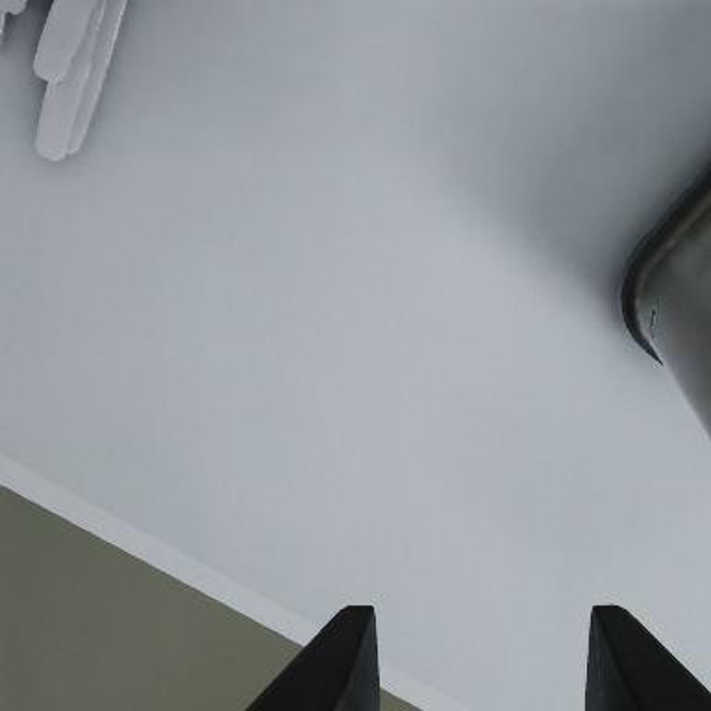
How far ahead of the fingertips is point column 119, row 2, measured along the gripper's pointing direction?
about 19.8cm
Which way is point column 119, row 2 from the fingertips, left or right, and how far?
left: 9.9cm
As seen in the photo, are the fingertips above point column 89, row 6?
no
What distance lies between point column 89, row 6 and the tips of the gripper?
about 22.5cm
